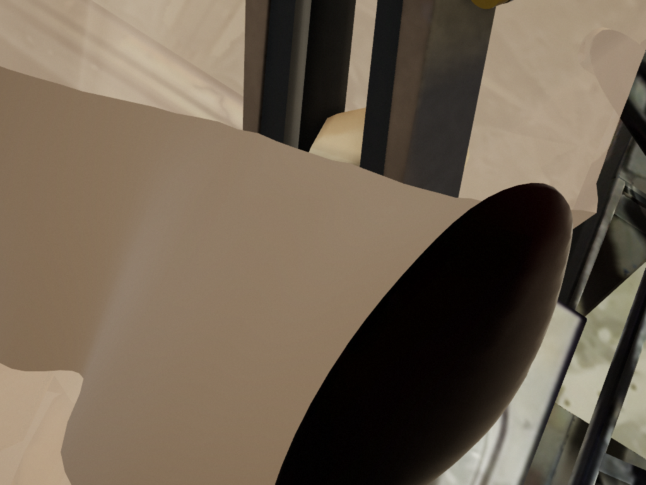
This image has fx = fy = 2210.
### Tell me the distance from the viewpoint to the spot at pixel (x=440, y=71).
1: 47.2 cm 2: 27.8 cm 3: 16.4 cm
1

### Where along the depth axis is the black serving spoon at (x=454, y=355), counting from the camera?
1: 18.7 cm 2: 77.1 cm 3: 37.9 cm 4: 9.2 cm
3

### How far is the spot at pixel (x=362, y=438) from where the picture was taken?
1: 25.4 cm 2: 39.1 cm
2

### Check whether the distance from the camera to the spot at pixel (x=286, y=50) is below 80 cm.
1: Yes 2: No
1

